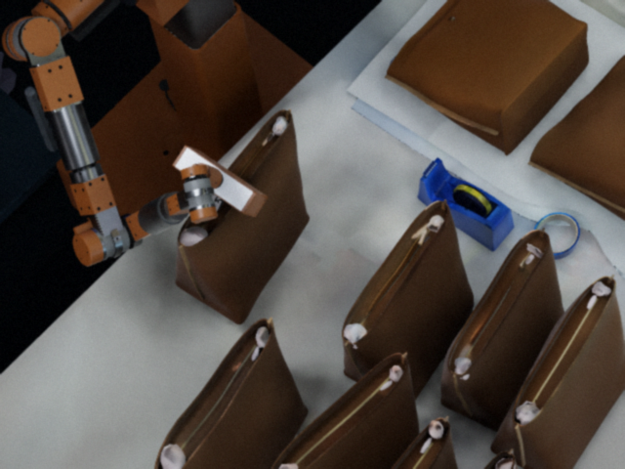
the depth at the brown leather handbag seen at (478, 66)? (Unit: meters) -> 4.77
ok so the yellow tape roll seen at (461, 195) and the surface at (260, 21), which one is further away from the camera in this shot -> surface at (260, 21)
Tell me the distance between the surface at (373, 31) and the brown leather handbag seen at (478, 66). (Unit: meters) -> 0.30
